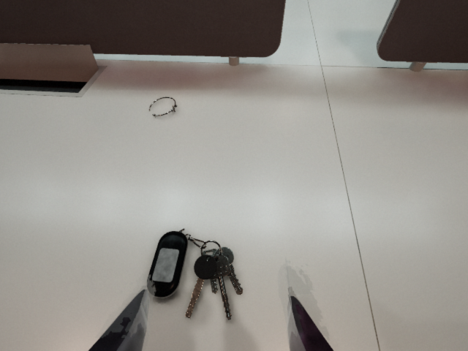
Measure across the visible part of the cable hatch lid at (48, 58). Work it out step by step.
True size: about 9.0 cm
Edges: (48, 80), (49, 44)
Size in pixels = sqrt((49 - 48)^2 + (80 - 44)^2) = 36 px
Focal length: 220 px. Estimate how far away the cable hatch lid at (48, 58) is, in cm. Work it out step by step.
Depth = focal length * true size / size in pixels = 220 * 9.0 / 36 = 55.0 cm
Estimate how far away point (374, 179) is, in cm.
32.3
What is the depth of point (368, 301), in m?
0.235
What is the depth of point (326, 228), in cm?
28.3
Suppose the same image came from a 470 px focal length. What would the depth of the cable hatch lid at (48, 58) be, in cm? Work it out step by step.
Depth = focal length * true size / size in pixels = 470 * 9.0 / 36 = 117.5 cm
